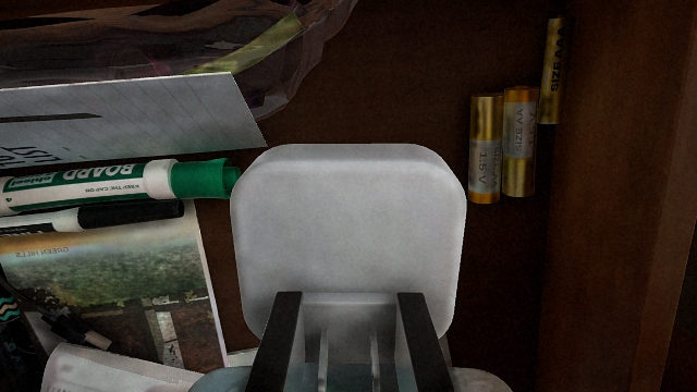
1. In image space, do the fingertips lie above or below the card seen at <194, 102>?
below
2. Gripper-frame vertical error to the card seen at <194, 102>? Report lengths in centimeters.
5.3 cm up
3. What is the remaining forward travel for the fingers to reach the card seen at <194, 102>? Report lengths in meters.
about 0.049 m
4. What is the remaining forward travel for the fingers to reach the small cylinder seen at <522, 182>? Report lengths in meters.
about 0.083 m
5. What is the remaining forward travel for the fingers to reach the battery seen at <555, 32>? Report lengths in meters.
about 0.087 m
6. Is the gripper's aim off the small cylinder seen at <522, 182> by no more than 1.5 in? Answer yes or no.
no
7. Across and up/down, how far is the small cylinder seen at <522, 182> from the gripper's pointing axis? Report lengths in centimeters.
7.7 cm right, 1.4 cm up
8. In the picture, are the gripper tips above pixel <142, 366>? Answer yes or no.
yes
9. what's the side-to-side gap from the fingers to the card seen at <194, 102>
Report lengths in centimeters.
5.3 cm left
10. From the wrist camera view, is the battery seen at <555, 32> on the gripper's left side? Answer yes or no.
no
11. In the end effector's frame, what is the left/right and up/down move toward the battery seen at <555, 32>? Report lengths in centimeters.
8.4 cm right, 7.6 cm up
